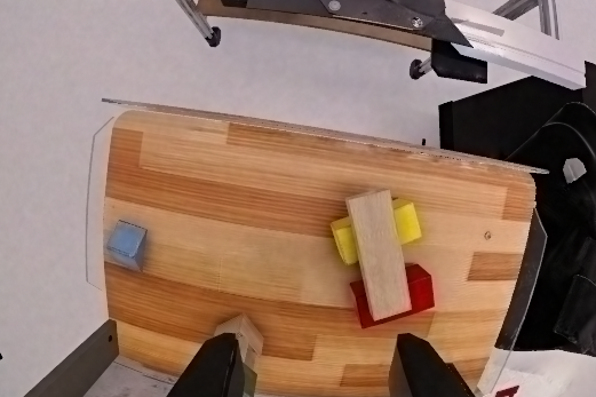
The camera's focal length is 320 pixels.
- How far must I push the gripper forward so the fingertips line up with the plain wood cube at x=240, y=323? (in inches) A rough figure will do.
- 4 in
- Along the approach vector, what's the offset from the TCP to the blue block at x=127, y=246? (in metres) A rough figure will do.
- 0.12 m
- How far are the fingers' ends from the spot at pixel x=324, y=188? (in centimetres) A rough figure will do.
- 15 cm
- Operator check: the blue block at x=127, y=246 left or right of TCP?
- left
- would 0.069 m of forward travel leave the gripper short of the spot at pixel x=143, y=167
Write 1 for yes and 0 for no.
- 1
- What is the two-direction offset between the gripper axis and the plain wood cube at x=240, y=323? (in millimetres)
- left 56 mm / down 89 mm
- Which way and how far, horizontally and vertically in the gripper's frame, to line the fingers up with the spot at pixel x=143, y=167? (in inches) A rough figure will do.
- left 5 in / up 1 in
